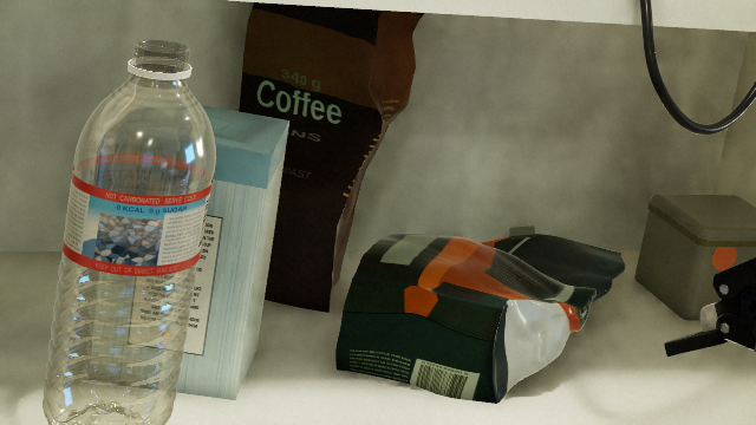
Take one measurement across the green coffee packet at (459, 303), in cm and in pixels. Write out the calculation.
Actual size ≈ 12.4 cm
Edges: (352, 277), (572, 331)
Size in the image = √((572 − 352)² + (331 − 277)²) = 227 px
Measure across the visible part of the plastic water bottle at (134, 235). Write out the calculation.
Actual size ≈ 6.2 cm
Edges: (65, 226), (201, 245)
Size in the image = √((201 − 65)² + (245 − 226)²) = 137 px
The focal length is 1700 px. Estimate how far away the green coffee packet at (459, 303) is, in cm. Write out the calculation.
Distance = focal length × actual size / size in the image = 1700 × 12.4 / 227 = 92.9 cm
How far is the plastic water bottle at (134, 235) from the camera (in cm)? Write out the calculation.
Distance = focal length × actual size / size in the image = 1700 × 6.2 / 137 = 76.9 cm
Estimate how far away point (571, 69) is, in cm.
111.1
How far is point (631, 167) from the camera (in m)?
1.15
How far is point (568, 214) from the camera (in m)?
1.15
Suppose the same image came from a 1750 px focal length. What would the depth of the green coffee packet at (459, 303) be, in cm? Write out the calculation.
Distance = focal length × actual size / size in the image = 1750 × 12.4 / 227 = 95.6 cm
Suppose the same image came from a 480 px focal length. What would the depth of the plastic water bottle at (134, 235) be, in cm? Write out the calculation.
Distance = focal length × actual size / size in the image = 480 × 6.2 / 137 = 21.7 cm
